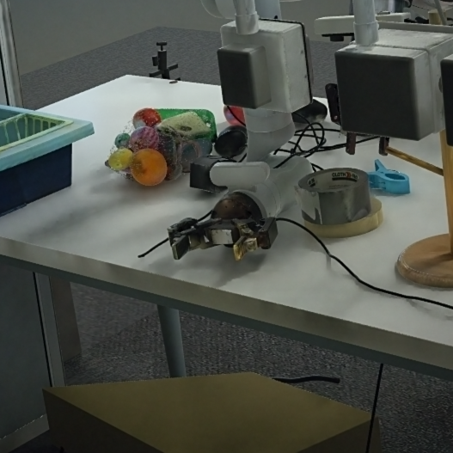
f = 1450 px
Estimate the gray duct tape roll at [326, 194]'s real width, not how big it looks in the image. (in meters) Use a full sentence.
In reality, the gray duct tape roll at [326, 194] is 0.11 metres wide.
